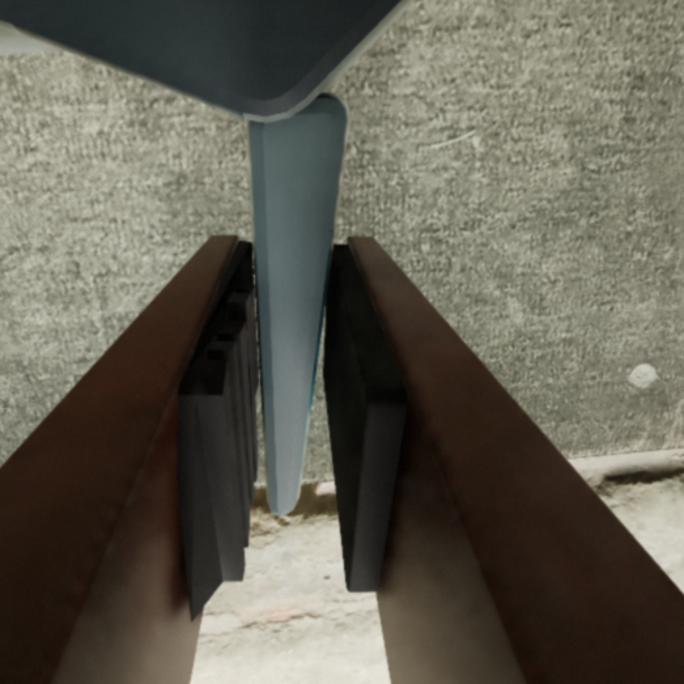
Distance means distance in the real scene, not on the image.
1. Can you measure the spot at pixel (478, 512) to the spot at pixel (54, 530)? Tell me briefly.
Around 20 millimetres.
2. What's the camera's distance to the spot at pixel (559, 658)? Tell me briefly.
Around 17 millimetres.
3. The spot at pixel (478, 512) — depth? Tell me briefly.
Depth: 22 millimetres.
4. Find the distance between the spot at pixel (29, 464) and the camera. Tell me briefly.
Roughly 21 millimetres.
